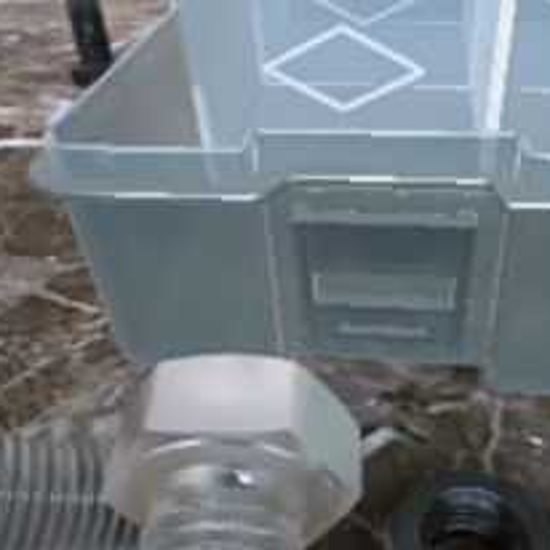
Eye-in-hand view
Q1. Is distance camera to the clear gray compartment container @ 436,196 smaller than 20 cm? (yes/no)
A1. Yes

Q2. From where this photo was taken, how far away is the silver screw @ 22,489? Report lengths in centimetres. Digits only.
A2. 8.8

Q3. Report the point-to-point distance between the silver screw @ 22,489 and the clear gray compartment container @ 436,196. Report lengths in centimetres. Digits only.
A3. 6.8

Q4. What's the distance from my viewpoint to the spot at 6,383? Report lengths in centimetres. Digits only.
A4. 13.4

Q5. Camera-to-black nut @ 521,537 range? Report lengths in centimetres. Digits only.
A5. 8.8

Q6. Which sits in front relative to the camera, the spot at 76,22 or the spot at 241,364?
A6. spot at 241,364

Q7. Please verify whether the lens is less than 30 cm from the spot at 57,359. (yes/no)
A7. Yes

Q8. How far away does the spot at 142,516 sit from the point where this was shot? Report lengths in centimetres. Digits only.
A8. 7.3

